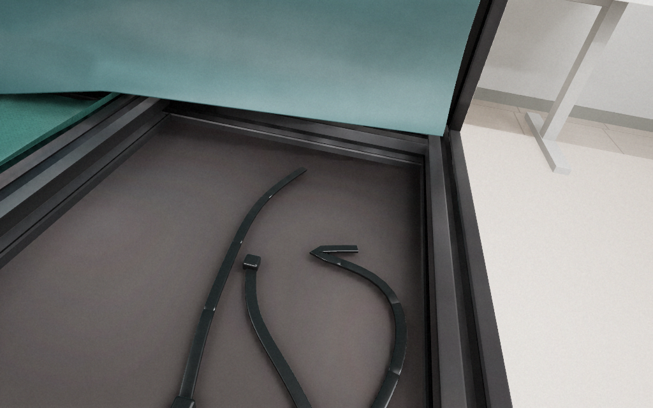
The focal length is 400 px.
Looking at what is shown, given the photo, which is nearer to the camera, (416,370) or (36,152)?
(416,370)

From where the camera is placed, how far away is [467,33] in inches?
8.07

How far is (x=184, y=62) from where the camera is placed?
216 millimetres

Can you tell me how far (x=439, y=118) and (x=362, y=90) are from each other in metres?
0.04

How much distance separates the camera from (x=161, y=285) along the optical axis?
0.14 metres

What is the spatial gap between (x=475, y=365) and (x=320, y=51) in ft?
0.55

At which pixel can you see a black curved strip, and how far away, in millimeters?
(388, 389), 121 millimeters

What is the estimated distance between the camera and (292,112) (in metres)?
0.21

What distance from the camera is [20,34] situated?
224 mm

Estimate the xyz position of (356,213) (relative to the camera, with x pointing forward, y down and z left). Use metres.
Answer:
(0.192, 0.004, -0.014)

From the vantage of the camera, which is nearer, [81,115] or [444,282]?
[444,282]

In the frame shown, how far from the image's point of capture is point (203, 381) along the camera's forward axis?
119mm

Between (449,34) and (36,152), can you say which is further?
(449,34)

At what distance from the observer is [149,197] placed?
0.598 ft

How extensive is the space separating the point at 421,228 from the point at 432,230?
0.075ft

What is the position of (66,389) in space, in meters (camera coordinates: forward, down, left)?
(0.113, 0.052, 0.073)

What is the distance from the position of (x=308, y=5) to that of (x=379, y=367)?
0.578 ft

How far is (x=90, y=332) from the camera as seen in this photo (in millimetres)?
127
